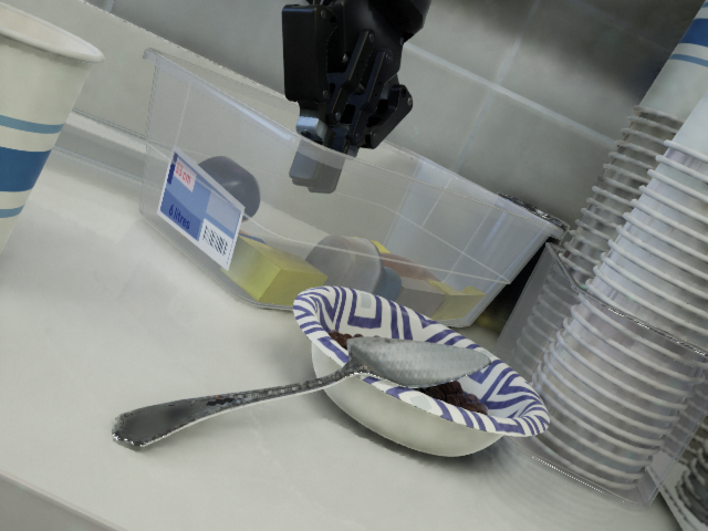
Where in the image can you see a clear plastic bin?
(451, 235)

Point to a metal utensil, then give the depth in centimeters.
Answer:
[419, 365], 39.2 centimeters

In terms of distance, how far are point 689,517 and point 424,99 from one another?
0.488m

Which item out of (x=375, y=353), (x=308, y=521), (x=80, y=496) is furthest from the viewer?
(x=375, y=353)

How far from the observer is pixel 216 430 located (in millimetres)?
331

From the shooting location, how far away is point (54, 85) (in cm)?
33.4

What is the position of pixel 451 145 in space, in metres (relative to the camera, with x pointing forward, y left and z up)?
(0.807, -0.101, 0.124)

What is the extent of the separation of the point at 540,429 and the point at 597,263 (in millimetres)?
196

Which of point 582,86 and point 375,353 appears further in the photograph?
point 582,86

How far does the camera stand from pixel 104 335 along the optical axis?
0.369m

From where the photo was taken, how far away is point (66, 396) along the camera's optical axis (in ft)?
1.001

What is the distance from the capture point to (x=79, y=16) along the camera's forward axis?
0.808 m

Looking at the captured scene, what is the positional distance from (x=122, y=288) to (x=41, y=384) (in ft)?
0.434

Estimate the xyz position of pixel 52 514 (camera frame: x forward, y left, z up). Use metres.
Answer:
(0.247, 0.096, -0.079)

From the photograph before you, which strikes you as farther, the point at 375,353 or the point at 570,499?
the point at 570,499

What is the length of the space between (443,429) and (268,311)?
0.165m

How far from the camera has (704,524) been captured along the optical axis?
1.419 ft

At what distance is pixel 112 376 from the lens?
335mm

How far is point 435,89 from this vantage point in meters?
0.799
